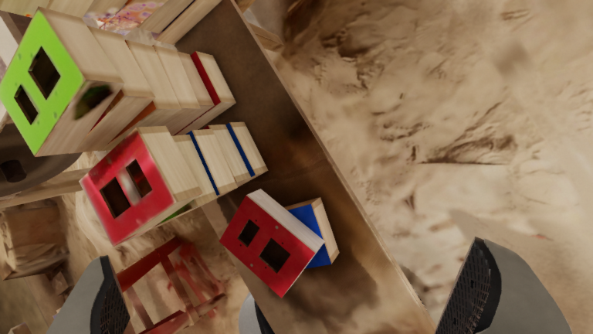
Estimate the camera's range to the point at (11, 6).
It's 31 cm away.
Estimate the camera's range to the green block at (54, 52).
It's 28 cm away.
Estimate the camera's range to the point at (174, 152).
It's 33 cm away.
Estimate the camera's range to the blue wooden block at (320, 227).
It's 41 cm away.
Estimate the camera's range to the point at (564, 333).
It's 7 cm away.
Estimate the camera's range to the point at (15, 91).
It's 31 cm away.
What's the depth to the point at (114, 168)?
Estimated at 32 cm.
